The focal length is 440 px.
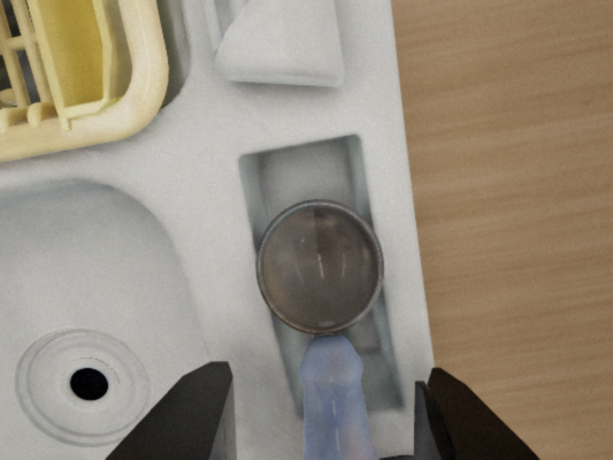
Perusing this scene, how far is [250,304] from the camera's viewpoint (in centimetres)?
13.3

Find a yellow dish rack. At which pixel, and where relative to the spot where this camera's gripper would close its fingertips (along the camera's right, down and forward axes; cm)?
(78, 69), offset (-6.8, -8.8, 2.3)

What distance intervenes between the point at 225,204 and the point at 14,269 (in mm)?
130

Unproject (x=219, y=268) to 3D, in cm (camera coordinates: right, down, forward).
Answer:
(-2.6, 1.1, 13.0)

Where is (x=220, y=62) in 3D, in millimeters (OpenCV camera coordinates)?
(-22, -42, 110)

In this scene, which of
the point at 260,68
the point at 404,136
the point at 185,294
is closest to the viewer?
the point at 260,68

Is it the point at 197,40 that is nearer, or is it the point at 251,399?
the point at 197,40

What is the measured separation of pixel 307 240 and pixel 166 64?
65 millimetres

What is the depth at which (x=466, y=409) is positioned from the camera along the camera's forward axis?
0.083 meters

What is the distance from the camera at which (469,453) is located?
7.2 cm

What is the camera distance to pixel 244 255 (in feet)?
0.422

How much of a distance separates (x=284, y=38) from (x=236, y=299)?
0.075 m

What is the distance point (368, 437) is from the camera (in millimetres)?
126

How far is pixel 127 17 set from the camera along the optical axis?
0.107 metres

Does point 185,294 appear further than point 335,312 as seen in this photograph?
Yes

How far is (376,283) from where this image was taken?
0.126 metres

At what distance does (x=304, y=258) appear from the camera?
0.466 ft

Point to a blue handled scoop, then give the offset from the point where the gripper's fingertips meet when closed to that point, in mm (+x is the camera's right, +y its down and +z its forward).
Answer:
(300, 280), offset (-6, -26, 41)

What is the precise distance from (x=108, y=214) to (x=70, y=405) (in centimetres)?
10.4
